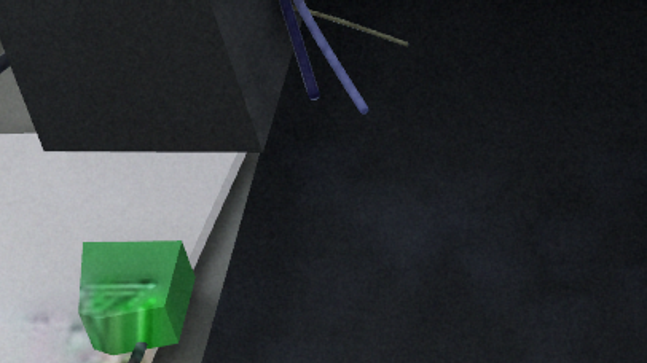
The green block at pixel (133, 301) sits 4.1 metres from the camera.
